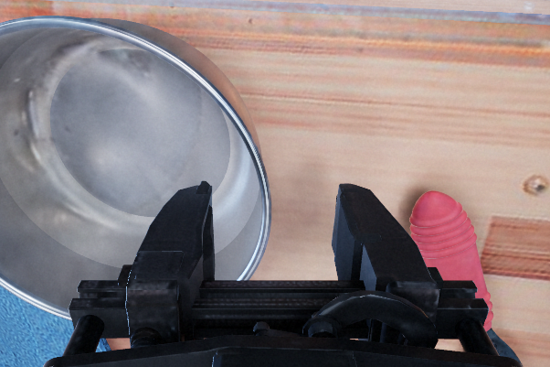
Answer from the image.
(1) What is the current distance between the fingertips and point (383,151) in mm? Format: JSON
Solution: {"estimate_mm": 56}
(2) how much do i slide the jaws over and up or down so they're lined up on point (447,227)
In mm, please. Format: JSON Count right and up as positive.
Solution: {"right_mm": 66, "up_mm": -18}
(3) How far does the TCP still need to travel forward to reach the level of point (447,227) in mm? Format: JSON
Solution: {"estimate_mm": 18}
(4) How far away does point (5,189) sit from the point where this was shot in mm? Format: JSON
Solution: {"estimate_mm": 195}
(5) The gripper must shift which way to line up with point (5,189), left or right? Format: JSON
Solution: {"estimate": "left"}
